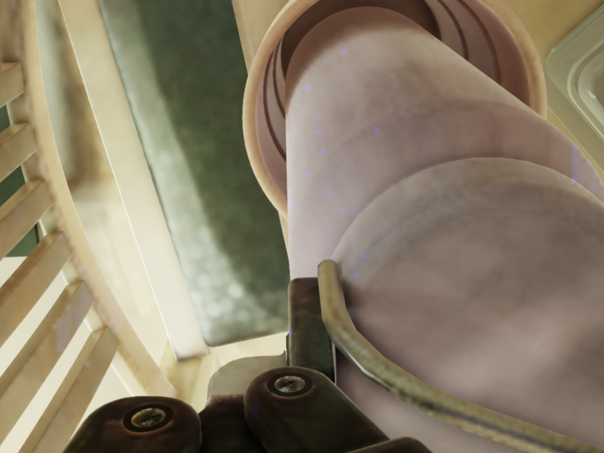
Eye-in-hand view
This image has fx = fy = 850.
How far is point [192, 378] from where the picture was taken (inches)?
31.2in

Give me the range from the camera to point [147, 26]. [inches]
27.8in

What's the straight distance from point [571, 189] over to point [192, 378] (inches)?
27.0in

